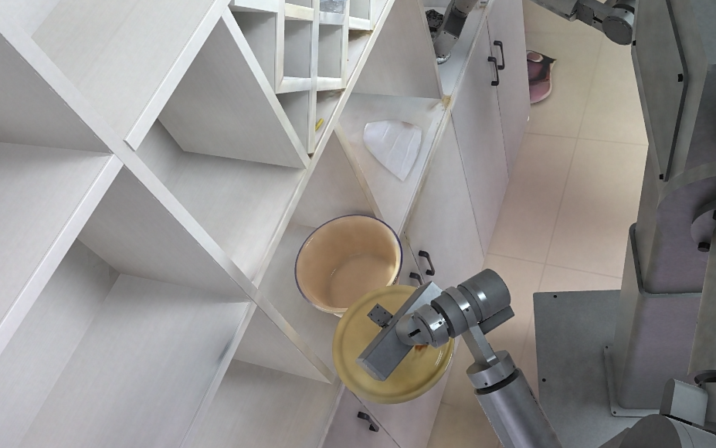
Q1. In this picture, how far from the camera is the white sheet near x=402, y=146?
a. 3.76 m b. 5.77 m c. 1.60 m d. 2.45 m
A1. c. 1.60 m

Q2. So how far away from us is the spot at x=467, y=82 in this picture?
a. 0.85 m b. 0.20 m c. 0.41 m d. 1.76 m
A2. d. 1.76 m

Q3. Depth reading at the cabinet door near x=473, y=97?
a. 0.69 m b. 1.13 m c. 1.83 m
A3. c. 1.83 m

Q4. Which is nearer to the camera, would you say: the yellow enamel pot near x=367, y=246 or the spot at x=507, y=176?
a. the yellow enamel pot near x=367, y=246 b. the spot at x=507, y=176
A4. a. the yellow enamel pot near x=367, y=246

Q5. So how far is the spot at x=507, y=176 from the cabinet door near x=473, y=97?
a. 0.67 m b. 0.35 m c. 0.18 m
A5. a. 0.67 m

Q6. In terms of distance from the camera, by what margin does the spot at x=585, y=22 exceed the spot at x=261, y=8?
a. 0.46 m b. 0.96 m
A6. a. 0.46 m

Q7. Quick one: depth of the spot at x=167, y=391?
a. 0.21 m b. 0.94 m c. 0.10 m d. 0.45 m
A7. b. 0.94 m

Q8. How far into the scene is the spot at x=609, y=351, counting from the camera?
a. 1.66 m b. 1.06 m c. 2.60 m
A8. a. 1.66 m

